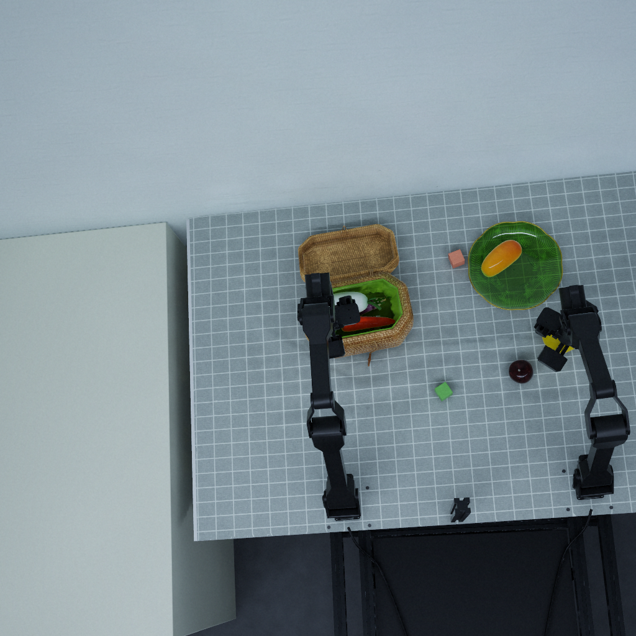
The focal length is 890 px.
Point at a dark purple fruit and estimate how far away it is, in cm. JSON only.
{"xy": [517, 374], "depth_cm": 226.3}
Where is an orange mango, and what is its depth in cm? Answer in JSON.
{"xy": [501, 257], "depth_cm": 232.3}
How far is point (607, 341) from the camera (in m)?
2.306
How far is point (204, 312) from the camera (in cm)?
246.8
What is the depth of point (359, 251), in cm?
242.1
